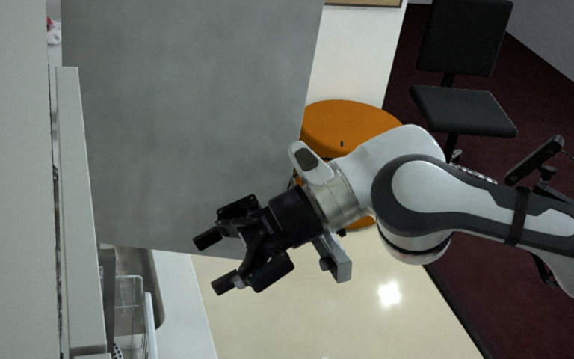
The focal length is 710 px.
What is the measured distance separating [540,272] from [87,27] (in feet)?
2.153

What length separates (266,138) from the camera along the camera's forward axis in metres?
1.030

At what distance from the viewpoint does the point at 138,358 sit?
5.090ft

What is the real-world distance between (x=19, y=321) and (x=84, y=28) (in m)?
0.642

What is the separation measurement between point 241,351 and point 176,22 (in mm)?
2019

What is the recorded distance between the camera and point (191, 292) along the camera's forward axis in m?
1.748

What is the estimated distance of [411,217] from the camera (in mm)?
793

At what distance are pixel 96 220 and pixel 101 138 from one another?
150 mm

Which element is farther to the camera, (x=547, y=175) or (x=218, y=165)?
(x=547, y=175)

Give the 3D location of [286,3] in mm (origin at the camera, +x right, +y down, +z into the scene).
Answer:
(0, -229, 920)

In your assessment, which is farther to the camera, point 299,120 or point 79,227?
point 299,120

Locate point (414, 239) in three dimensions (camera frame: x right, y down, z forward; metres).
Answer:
(0.150, 0.071, 0.830)

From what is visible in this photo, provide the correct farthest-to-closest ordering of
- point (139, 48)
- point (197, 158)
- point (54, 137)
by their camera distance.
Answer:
point (54, 137)
point (197, 158)
point (139, 48)

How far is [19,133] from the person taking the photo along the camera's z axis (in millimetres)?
526

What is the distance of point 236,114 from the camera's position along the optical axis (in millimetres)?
1008

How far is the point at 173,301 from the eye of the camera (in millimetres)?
1715

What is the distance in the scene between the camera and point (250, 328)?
2.864 metres
